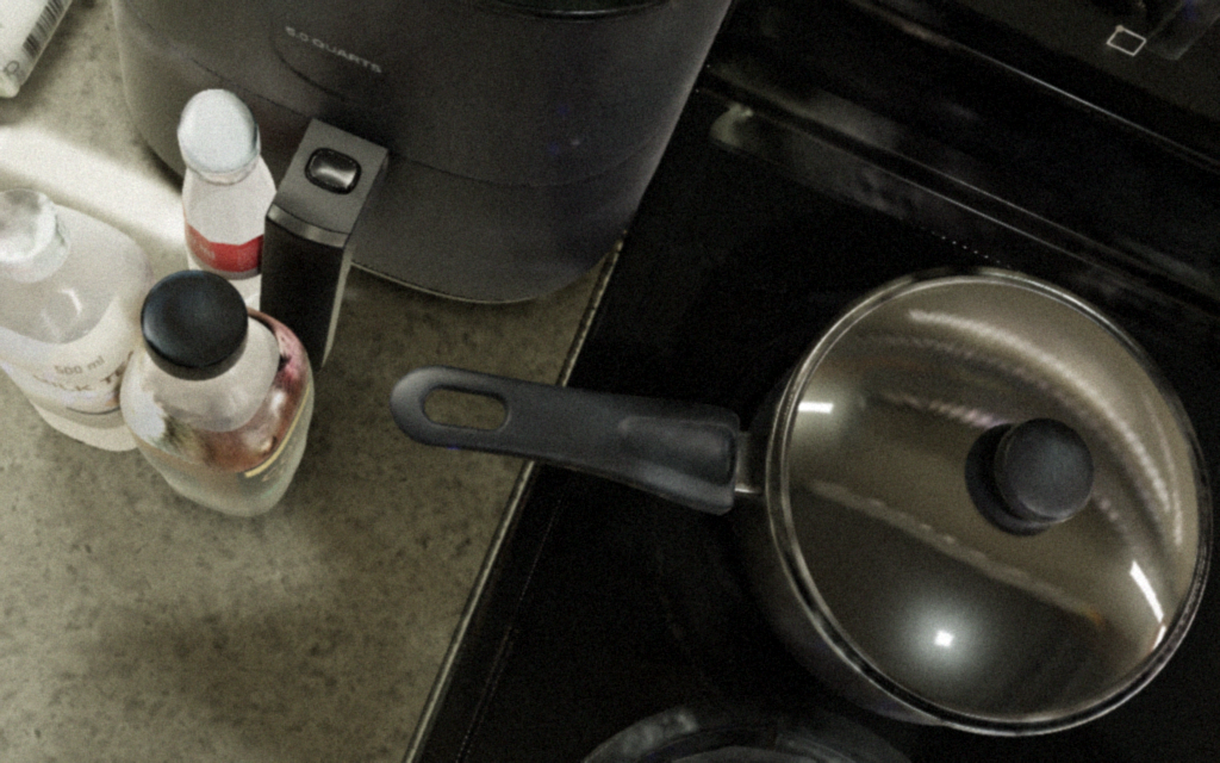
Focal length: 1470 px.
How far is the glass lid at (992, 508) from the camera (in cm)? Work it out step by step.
True span ≈ 19.5 cm
Edges: (881, 285), (1097, 717)
Apparent span = √((1097 - 881)² + (717 - 285)²) = 483 px
Depth = focal length × true span / apparent span = 1470 × 19.5 / 483 = 59.3 cm
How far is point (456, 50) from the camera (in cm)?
50.0
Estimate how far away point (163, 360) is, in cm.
49.3
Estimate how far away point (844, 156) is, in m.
0.74
